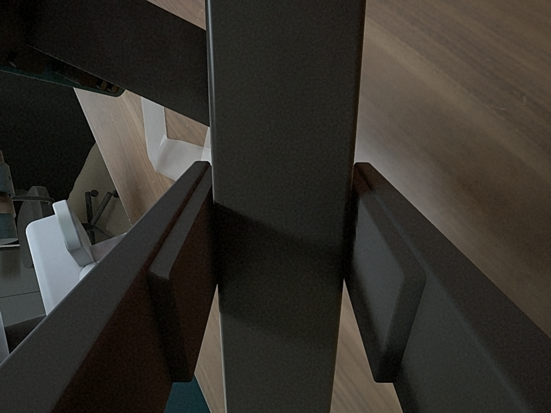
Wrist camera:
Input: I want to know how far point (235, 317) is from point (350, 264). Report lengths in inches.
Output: 1.1 inches.
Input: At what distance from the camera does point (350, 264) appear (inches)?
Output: 2.5 inches.
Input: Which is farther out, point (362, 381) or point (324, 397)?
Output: Point (362, 381).
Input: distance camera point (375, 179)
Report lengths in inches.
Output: 2.5 inches.
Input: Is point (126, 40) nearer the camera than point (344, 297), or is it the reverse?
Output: Point (126, 40).
